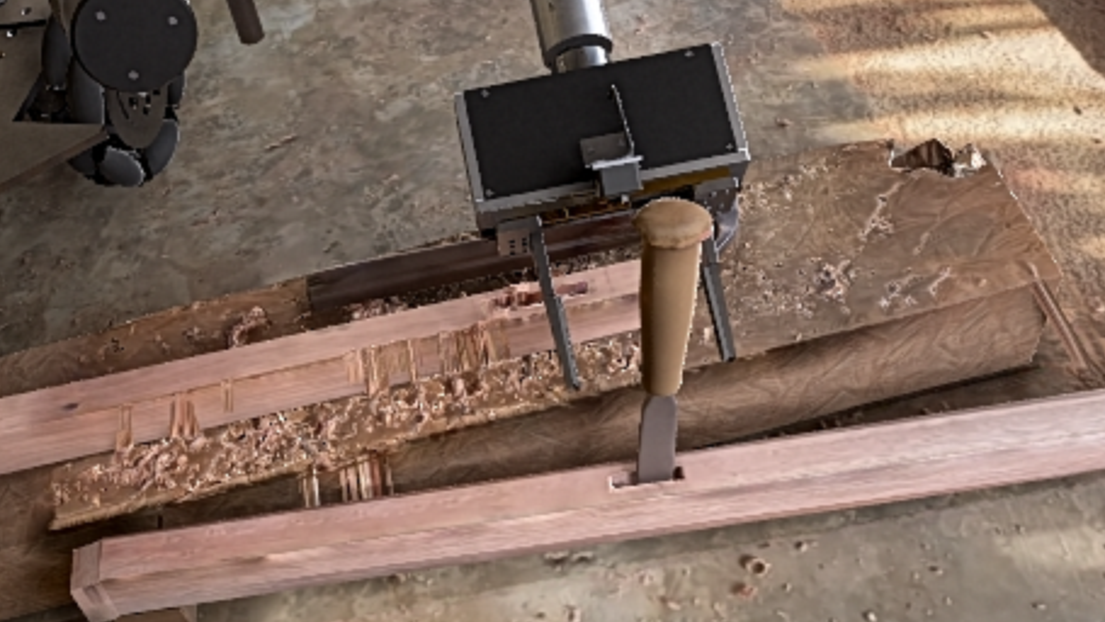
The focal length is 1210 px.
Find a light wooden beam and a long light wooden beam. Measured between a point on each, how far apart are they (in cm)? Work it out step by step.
Light wooden beam: pixel (244, 392), depth: about 78.4 cm
Long light wooden beam: pixel (438, 543), depth: about 76.8 cm
Difference across the image: about 15.8 cm
Depth difference = 78.4 - 76.8 = 1.6 cm
Straight-line distance = sqrt(difference across the image^2 + depth difference^2) = sqrt(15.8^2 + 1.6^2) = 15.9 cm
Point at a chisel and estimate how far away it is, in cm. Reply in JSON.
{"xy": [666, 309], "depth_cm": 66.1}
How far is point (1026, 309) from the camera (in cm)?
80.5
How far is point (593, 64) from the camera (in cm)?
72.0
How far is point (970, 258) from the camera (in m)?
0.801
